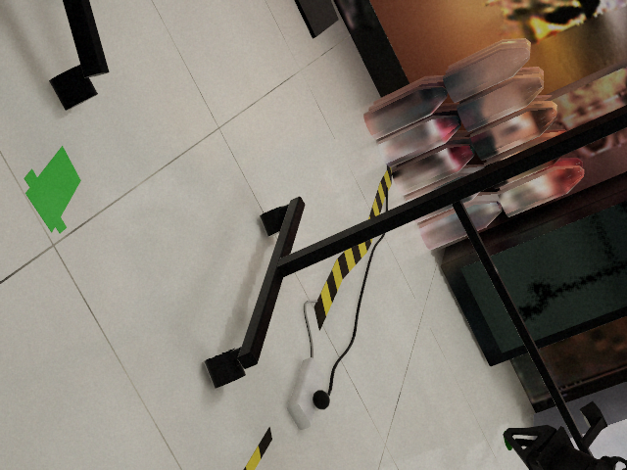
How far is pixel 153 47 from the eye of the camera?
204.8cm

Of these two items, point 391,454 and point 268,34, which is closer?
point 391,454

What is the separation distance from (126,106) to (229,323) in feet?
1.40

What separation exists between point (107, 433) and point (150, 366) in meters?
0.18

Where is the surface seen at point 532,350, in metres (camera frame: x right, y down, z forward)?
(0.405, 0.213, 1.923)

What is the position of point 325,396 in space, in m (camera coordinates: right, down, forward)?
(0.023, 0.308, 1.983)

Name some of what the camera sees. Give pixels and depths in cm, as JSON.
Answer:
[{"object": "whiteboard stand", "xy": [279, 219], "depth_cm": 216.9}, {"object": "black power cable", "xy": [318, 400], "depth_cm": 197.5}]

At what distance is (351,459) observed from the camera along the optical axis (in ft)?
6.96

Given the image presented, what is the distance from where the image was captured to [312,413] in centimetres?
196.4

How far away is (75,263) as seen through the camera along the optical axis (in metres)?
1.48

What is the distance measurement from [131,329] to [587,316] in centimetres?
222.3

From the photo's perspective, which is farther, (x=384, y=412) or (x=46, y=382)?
(x=384, y=412)

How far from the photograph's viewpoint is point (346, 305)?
2480 mm

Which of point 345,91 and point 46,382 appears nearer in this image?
point 46,382

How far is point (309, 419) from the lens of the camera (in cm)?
194.0

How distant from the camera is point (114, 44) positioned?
6.198 feet

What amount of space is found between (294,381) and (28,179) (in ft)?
2.50

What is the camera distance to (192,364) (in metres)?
1.67
